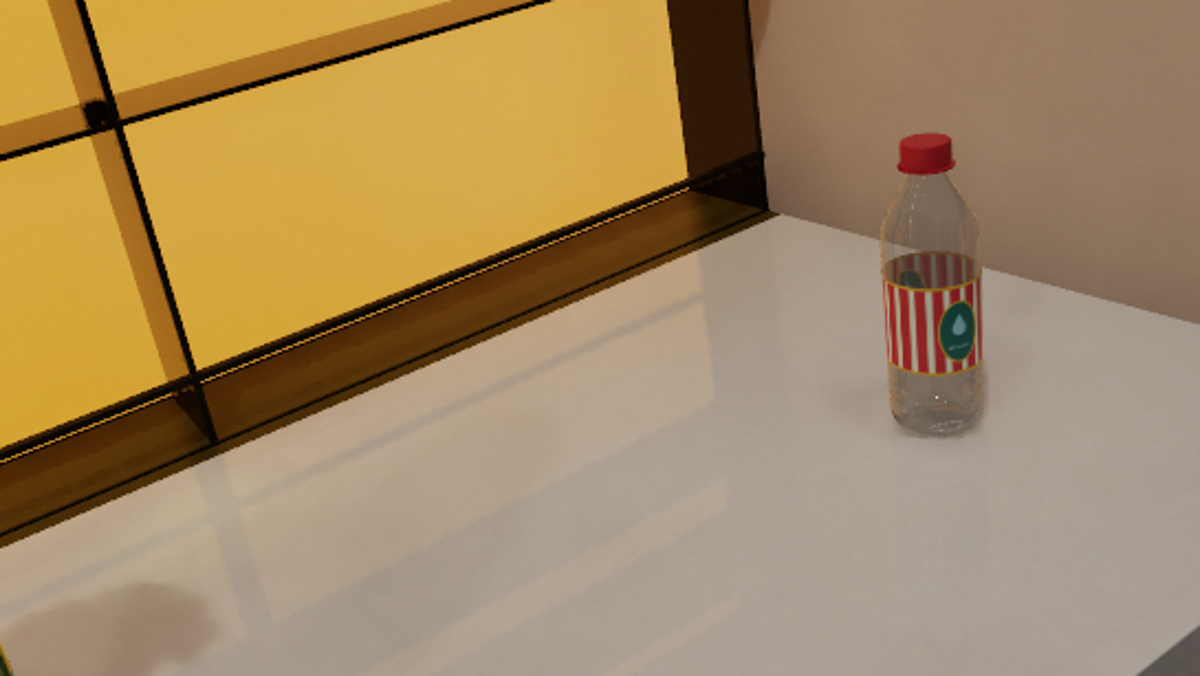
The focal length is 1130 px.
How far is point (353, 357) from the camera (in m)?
1.022
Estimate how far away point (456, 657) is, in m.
0.630
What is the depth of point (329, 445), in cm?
87.9
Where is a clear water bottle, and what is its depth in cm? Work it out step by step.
Pixel: (943, 338)
Opposite edges: (925, 132), (937, 435)
Span in pixels = sqrt((937 - 925)**2 + (435 - 132)**2) = 303 px
Actual span ~ 19.7 cm
Distance = focal length * actual span / span in pixels = 1130 * 19.7 / 303 = 73.5 cm
